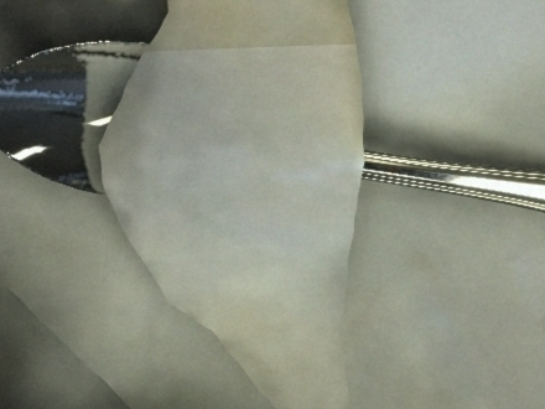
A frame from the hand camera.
The image puts the paper napkin seen at 245,37 at a depth of 23.2 cm.
In the real scene, the surface at 284,151 and the paper napkin seen at 245,37 are separated by 2.5 cm, point to point.
Measured from the camera, the surface at 471,118 is 24.5 cm away.
The image puts the surface at 254,153 at a depth of 23.6 cm.
From the lens, the surface at 105,45 is about 23.3 cm away.
